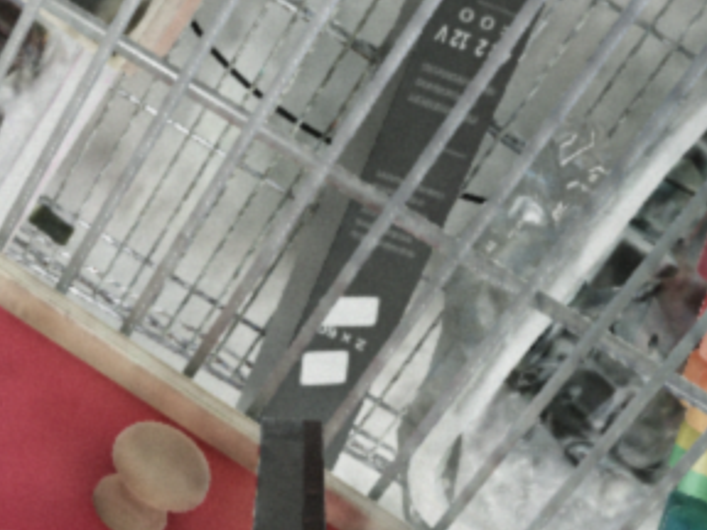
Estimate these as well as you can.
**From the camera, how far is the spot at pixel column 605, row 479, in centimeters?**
90.0 cm.

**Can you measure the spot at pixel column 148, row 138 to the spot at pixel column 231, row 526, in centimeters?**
9.7 cm.

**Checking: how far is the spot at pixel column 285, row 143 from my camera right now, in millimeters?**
337 mm.

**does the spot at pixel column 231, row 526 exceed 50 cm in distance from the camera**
No.

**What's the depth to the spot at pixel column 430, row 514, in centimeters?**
88.7 cm.

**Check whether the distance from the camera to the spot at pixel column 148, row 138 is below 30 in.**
Yes.

